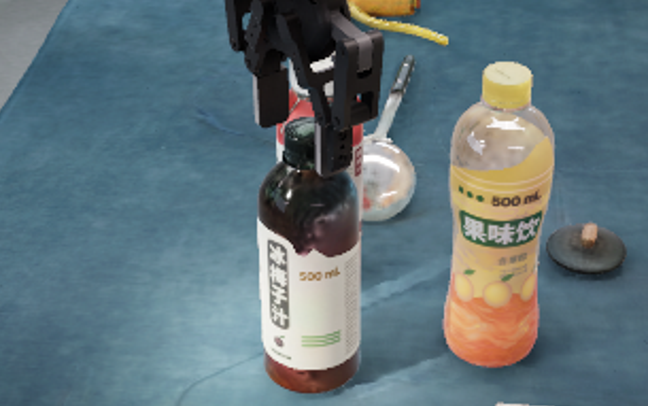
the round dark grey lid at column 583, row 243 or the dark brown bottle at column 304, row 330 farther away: round dark grey lid
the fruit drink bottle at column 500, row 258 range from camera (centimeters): 87.4
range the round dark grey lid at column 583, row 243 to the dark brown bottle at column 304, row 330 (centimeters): 25.2
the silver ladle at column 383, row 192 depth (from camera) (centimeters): 106.5
